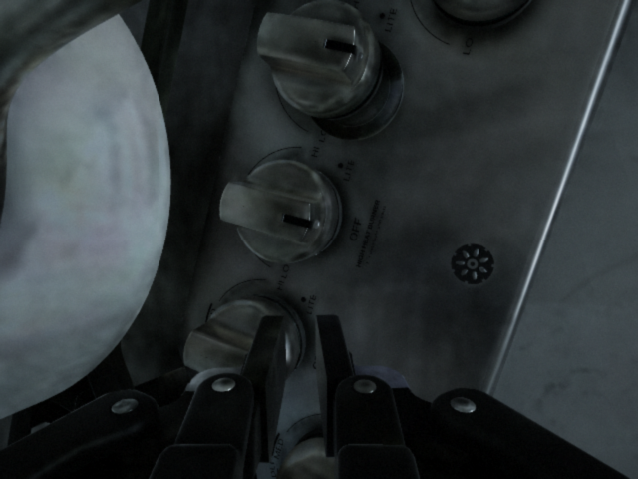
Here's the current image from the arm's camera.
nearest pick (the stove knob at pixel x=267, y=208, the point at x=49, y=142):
the point at x=49, y=142
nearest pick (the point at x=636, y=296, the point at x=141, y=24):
the point at x=636, y=296
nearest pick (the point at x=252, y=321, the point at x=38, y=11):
the point at x=38, y=11
